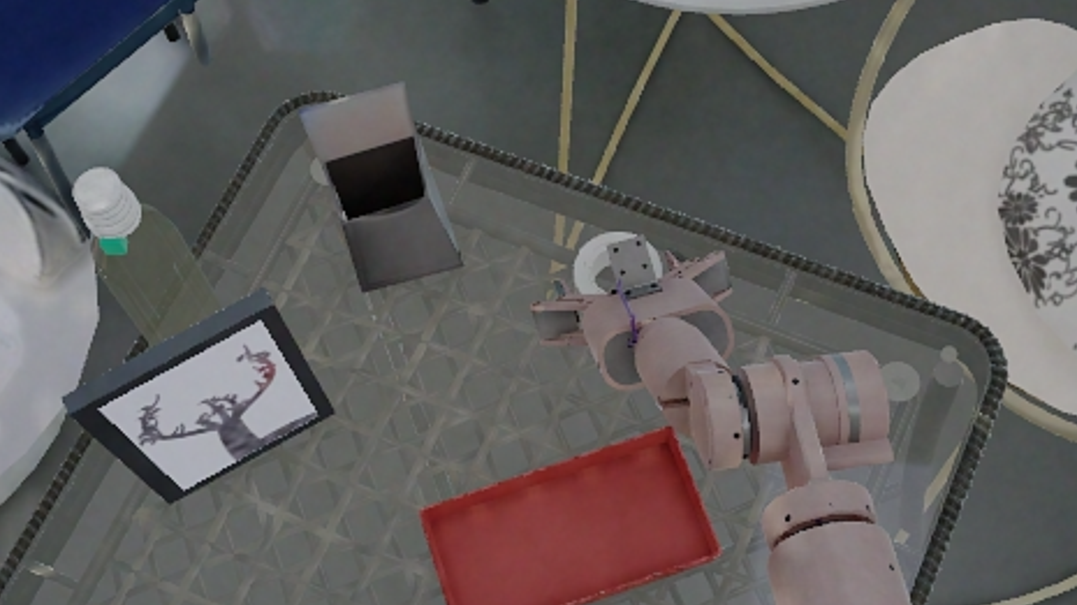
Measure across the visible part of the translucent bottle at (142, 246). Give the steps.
True size ≈ 6.2 cm
Opposite edges: (99, 273), (175, 227)
Size in the image = √((175 − 99)² + (273 − 227)²) = 89 px
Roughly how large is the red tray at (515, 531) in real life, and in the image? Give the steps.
True size ≈ 20.0 cm
Opposite edges: (437, 578), (697, 491)
Size in the image = √((697 − 437)² + (578 − 491)²) = 274 px
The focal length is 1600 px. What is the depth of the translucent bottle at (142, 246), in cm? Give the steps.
Depth = focal length × true size ÷ size in the image = 1600 × 6.2 ÷ 89 = 111.5 cm
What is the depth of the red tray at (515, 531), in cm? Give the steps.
Depth = focal length × true size ÷ size in the image = 1600 × 20.0 ÷ 274 = 116.8 cm
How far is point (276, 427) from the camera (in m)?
1.198
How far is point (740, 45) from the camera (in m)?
2.088
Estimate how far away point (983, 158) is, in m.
1.506
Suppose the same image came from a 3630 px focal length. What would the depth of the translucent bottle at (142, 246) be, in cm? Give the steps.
Depth = focal length × true size ÷ size in the image = 3630 × 6.2 ÷ 89 = 252.9 cm
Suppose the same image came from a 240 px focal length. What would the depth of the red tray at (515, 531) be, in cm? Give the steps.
Depth = focal length × true size ÷ size in the image = 240 × 20.0 ÷ 274 = 17.5 cm
